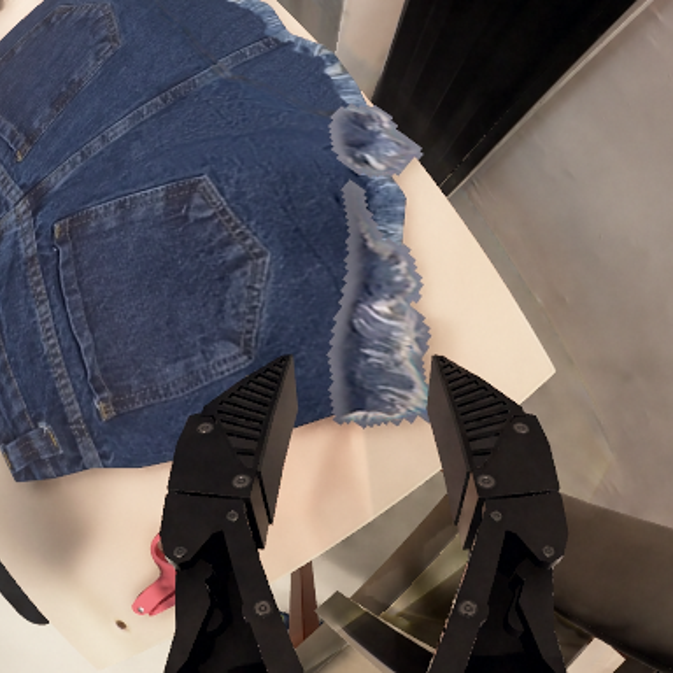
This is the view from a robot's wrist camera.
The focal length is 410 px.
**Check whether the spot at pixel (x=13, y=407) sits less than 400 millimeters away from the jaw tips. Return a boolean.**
True

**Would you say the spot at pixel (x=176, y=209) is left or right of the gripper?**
Hmm, left.

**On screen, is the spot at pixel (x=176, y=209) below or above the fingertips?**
In the image, the spot at pixel (x=176, y=209) is above the fingertips.

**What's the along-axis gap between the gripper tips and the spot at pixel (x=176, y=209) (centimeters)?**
Estimated 7.7 centimeters.

